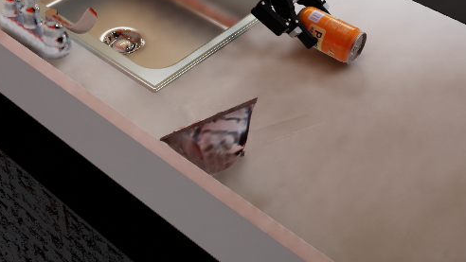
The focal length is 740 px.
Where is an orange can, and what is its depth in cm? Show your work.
Pixel: (321, 23)
Opposite edges: (320, 50), (336, 17)
Size in the image = √((336 − 320)² + (50 − 17)²) = 37 px
Real size ≈ 5.5 cm
Distance = focal length × real size / size in the image = 740 × 5.5 / 37 = 110.0 cm
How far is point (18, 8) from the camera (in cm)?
117.5
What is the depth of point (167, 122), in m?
1.024
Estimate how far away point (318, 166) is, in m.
0.961
